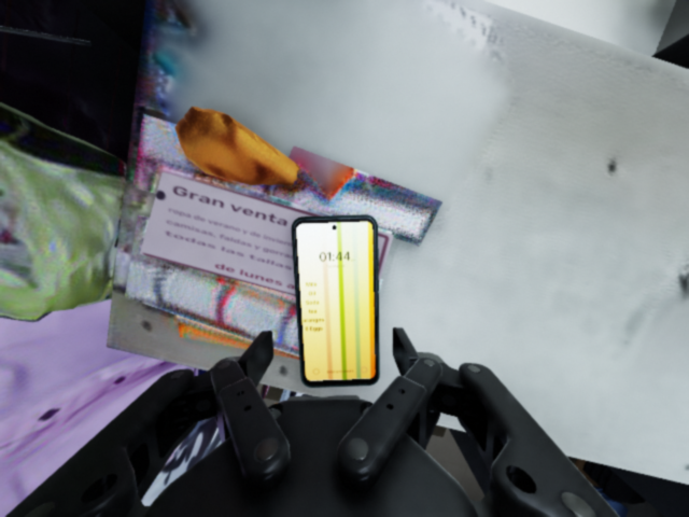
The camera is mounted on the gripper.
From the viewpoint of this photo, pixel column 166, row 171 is 191 mm away.
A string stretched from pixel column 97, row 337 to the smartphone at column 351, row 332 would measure 451 mm.
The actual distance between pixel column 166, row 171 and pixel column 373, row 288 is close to 225 mm.
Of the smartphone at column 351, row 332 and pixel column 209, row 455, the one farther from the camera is the smartphone at column 351, row 332.
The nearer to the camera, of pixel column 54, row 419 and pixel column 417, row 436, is pixel column 417, row 436.
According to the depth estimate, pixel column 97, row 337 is 339 mm from the camera.
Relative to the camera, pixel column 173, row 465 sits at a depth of 412 mm.
